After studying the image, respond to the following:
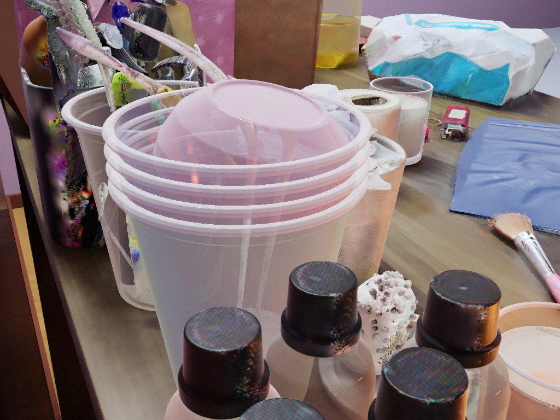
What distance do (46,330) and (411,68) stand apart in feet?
2.541

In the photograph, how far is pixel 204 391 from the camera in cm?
16.5

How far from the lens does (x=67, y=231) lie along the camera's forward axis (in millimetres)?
404

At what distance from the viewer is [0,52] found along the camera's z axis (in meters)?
0.585

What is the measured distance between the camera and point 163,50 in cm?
41.6

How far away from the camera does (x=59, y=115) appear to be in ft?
1.212

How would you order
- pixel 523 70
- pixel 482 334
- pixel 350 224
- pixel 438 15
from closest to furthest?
pixel 482 334
pixel 350 224
pixel 523 70
pixel 438 15

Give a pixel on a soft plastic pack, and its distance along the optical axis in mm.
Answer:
(406, 40), 740 mm

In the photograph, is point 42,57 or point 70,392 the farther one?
point 70,392

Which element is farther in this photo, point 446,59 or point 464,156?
point 446,59

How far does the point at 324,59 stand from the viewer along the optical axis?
84.6 cm

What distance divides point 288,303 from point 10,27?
512 millimetres

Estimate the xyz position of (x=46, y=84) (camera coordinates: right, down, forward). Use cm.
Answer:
(-14.9, -8.0, 40.9)

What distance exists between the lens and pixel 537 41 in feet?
2.279

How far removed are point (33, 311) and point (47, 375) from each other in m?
0.254

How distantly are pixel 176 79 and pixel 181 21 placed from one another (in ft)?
0.122

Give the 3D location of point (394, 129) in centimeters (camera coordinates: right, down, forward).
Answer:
(8.4, -5.9, 47.5)

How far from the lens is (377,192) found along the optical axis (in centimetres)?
32.2
